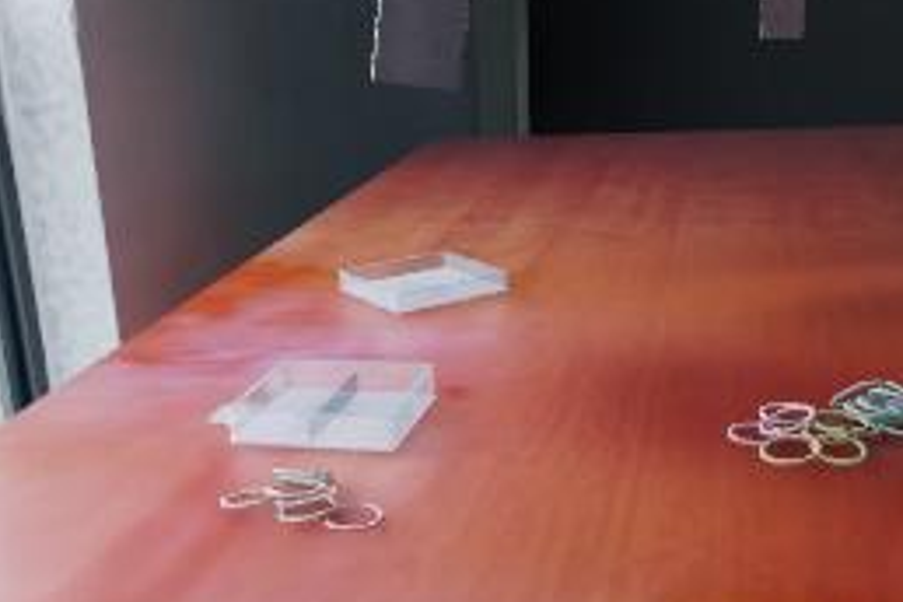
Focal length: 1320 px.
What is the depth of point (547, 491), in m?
0.447
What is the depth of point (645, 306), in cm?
65.8
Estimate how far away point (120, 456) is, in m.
0.504
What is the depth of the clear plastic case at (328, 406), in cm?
52.4
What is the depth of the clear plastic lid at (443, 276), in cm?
70.9
